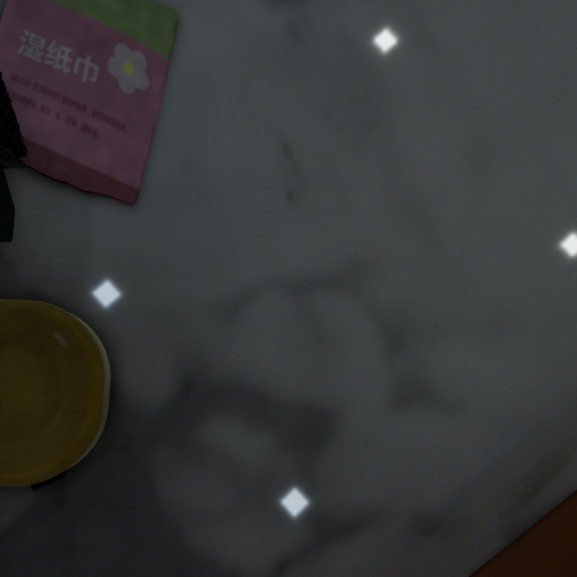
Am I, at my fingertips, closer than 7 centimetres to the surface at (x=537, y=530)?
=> no
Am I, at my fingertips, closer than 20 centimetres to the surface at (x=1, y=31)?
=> yes
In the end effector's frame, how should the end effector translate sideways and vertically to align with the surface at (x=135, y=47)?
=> right 2.6 centimetres and up 11.0 centimetres
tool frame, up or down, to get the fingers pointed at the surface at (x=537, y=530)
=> down
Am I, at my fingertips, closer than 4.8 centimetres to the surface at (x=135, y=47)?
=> no
